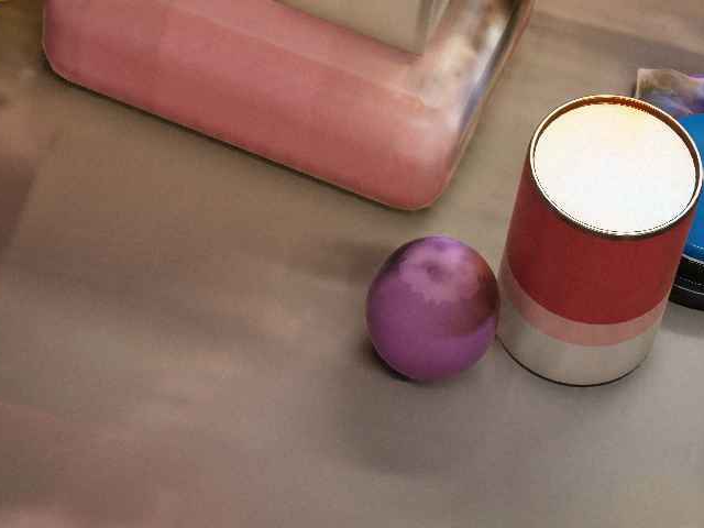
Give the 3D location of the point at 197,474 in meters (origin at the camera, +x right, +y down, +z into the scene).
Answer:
(-0.059, 0.080, 1.280)

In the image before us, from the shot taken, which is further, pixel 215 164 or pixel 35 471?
pixel 215 164

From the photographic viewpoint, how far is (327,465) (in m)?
1.288

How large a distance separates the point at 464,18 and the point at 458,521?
0.677ft

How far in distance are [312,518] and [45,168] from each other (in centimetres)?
19.1

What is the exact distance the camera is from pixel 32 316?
4.311 feet

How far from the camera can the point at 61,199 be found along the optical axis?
4.421 feet

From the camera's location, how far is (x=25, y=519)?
4.138 ft

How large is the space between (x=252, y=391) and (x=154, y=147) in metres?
0.122

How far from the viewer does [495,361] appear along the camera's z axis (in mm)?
1324

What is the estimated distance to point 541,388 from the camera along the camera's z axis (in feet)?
4.326

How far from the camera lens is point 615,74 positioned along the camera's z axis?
1.414m

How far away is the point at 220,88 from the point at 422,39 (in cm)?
8.3

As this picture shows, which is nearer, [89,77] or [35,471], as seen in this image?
[35,471]

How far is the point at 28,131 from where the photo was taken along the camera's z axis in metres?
1.365

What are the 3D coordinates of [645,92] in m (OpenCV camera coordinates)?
(0.121, -0.071, 1.394)
